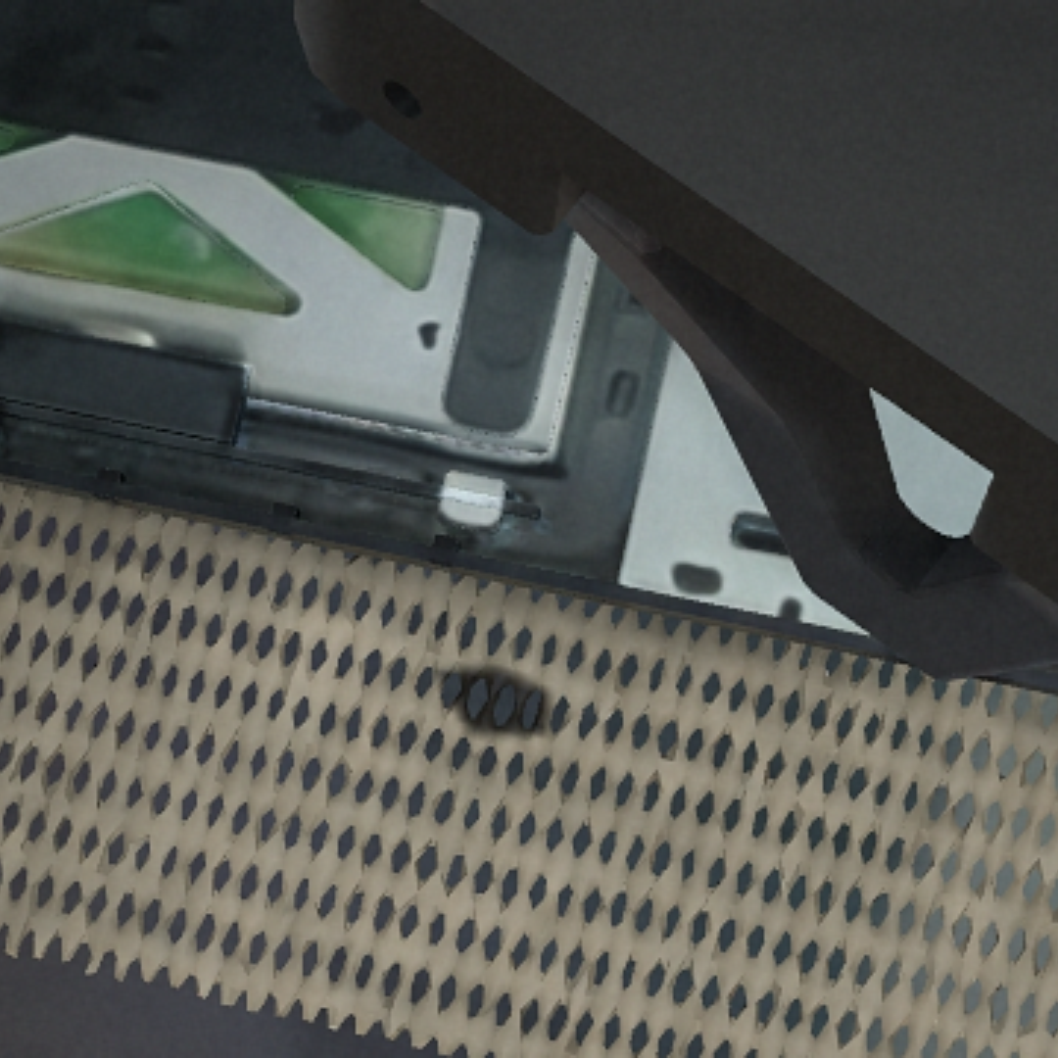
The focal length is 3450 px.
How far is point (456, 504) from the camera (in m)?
0.387
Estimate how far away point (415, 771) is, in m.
0.387
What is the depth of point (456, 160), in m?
0.175
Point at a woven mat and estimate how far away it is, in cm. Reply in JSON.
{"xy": [665, 703], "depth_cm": 38.7}
